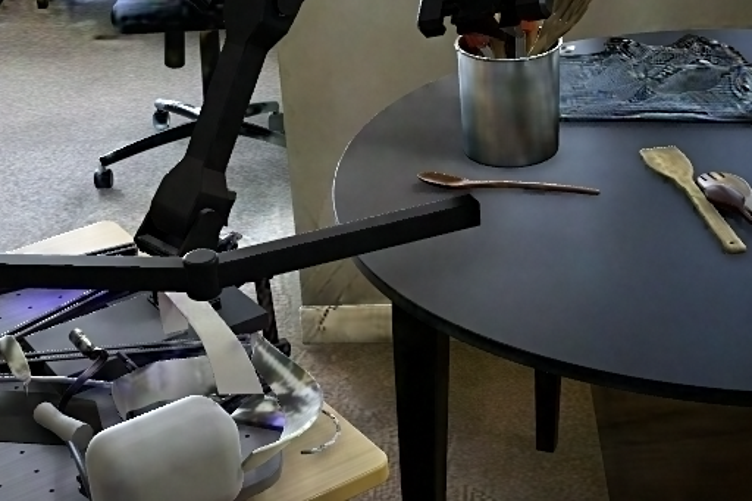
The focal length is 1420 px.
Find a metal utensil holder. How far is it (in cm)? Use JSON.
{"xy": [528, 113], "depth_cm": 187.9}
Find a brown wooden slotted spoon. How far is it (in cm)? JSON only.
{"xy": [550, 28], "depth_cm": 184.4}
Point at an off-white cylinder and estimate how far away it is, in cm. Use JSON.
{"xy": [62, 426], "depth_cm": 144.7}
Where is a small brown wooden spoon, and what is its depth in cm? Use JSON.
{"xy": [426, 177], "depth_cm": 188.7}
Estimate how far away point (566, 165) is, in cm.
191.0
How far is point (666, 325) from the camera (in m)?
1.530
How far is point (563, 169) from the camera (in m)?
1.899
